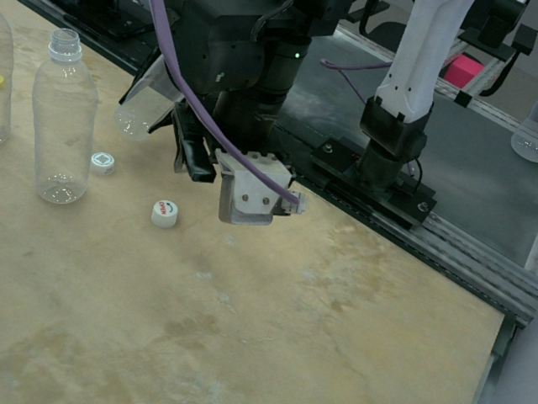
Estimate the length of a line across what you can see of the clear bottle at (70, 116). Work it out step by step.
Actual size ≈ 6.2 cm
Edge pixels: (33, 116), (94, 116)
Size in the image = 94 − 33 = 61 px
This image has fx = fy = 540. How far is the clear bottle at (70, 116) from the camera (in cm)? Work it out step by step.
Distance = focal length × actual size / size in the image = 540 × 6.2 / 61 = 54.9 cm
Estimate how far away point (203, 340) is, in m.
0.568
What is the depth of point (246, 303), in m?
0.620
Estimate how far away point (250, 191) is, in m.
0.446
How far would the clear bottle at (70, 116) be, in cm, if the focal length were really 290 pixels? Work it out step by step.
Distance = focal length × actual size / size in the image = 290 × 6.2 / 61 = 29.5 cm
